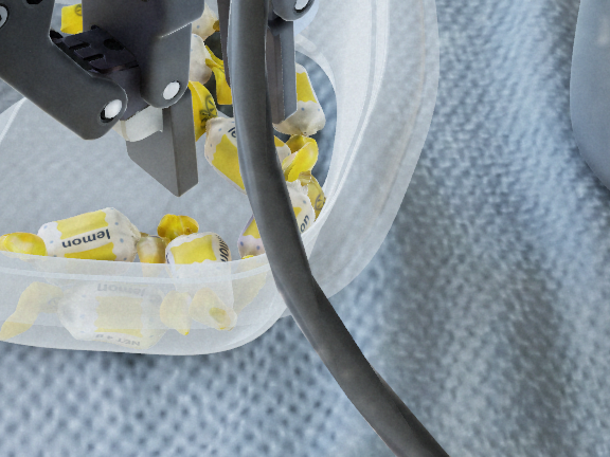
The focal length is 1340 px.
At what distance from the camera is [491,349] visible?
13.23 inches

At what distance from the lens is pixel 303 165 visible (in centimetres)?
34.9

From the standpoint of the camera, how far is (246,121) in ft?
0.454

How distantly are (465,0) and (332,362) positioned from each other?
30.9 centimetres

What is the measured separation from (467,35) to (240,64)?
0.290 meters

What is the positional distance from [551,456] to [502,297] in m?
0.047

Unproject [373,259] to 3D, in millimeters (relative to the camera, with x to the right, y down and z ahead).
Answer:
(18, 8, 354)

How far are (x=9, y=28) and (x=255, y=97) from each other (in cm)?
13.3

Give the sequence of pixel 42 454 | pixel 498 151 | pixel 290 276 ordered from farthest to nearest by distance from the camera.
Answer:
pixel 498 151, pixel 42 454, pixel 290 276

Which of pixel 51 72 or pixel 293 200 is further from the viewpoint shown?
pixel 293 200

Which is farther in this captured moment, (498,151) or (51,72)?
(498,151)

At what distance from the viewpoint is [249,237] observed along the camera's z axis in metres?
0.340

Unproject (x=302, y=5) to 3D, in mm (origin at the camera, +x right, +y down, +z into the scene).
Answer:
(-1, -54, 327)

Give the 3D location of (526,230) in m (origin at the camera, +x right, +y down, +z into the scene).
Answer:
(0.061, 0.000, 0.367)

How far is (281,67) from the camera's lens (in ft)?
1.122

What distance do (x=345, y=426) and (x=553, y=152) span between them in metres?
0.110

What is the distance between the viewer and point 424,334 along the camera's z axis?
0.339 meters

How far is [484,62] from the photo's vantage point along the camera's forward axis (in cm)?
41.0

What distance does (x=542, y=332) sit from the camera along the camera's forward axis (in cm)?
34.3

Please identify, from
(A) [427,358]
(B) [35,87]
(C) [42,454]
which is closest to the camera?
(B) [35,87]

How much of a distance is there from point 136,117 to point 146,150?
0.029 meters

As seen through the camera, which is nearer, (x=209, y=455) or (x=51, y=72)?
(x=51, y=72)

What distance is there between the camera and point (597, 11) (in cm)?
33.7
